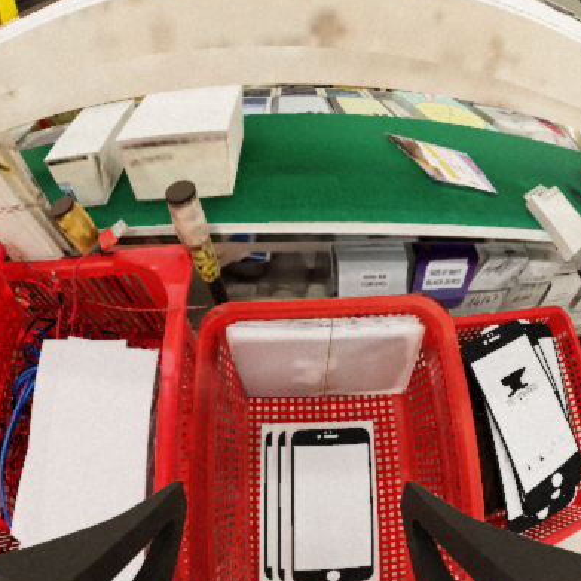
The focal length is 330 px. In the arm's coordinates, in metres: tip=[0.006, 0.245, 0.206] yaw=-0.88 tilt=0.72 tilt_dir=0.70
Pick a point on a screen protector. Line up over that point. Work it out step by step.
Screen protector: at (330, 453)
Spot straight below the gripper: (295, 478)
Offset right in the picture ≈ 0.031 m
Offset up in the picture ≈ 0.021 m
Picture right, in the arm's axes = (cos(yaw), sin(yaw)) = (cos(-0.88), sin(-0.88)) = (0.637, -0.771)
Picture up, in the arm's axes = (-sin(yaw), cos(yaw)) = (0.771, 0.637)
Move = offset right × picture right + offset up × picture up = 0.031 × (0.637, -0.771) + 0.021 × (0.771, 0.637) = (0.036, -0.011) m
Target = tip + move = (0.006, 0.245) + (0.036, -0.011) = (0.042, 0.234) m
Distance to move = √(0.036² + (-0.011)²) = 0.038 m
Lined up before moving (within 0.02 m)? 0.038 ≥ 0.02, so no
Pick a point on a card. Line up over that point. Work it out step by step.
Card: at (443, 159)
Spot straight below the gripper: (295, 478)
Offset right in the picture ≈ 0.151 m
Offset up in the picture ≈ 0.274 m
Picture right, in the arm's axes = (cos(yaw), sin(yaw)) = (cos(-0.88), sin(-0.88)) = (0.637, -0.771)
Picture up, in the arm's axes = (-sin(yaw), cos(yaw)) = (0.771, 0.637)
Move = offset right × picture right + offset up × picture up = 0.151 × (0.637, -0.771) + 0.274 × (0.771, 0.637) = (0.307, 0.058) m
Target = tip + move = (0.006, 0.245) + (0.307, 0.058) = (0.313, 0.303) m
Distance to move = √(0.307² + 0.058²) = 0.312 m
Lined up before moving (within 0.02 m)? 0.312 ≥ 0.02, so no
